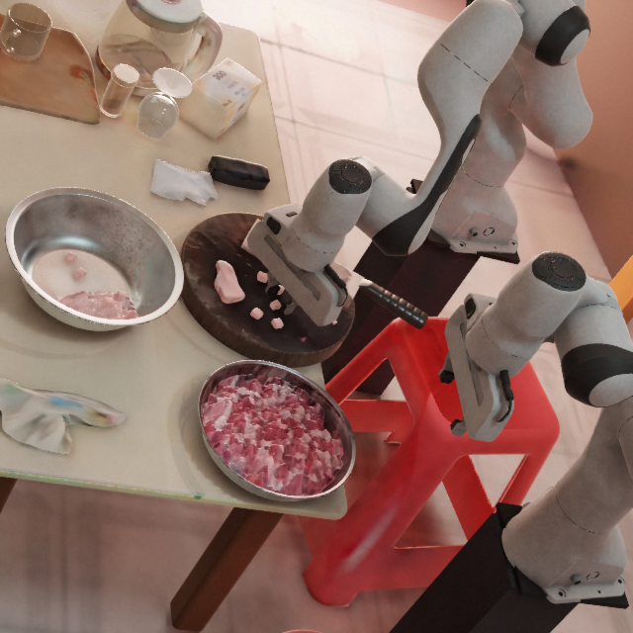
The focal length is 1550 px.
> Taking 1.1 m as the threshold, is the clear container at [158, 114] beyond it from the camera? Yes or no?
Yes
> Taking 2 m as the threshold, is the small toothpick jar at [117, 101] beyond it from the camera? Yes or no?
Yes
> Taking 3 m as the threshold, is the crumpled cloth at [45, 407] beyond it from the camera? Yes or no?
No
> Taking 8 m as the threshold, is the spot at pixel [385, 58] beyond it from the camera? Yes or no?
No
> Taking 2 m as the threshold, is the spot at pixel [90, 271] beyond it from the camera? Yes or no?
Yes
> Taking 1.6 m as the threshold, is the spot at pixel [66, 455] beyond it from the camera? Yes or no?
Yes
